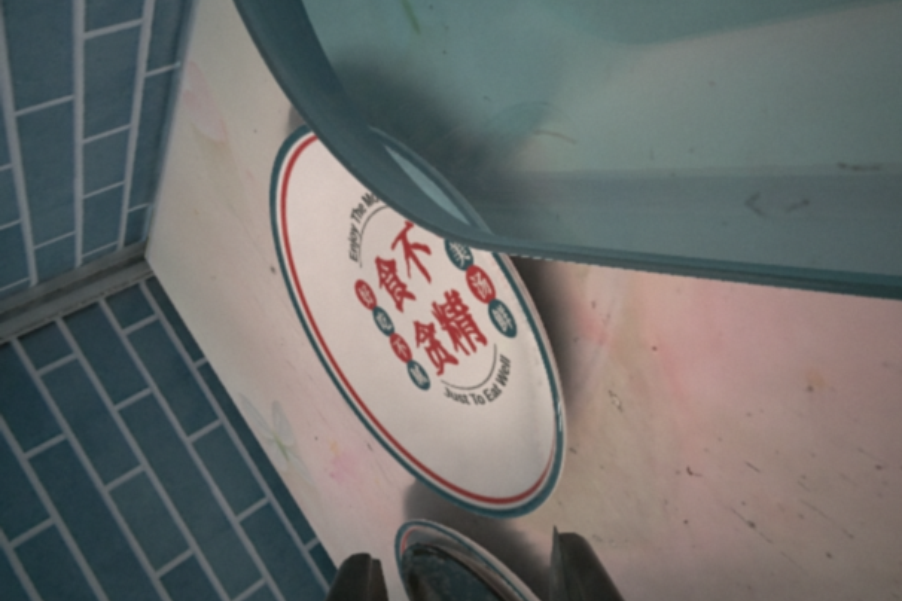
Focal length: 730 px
nearest to gripper (the spot at pixel 675,493 | the spot at pixel 371,427): spot at pixel 675,493
the spot at pixel 753,479 lateral offset from the fingertips (cm): right by 9.9
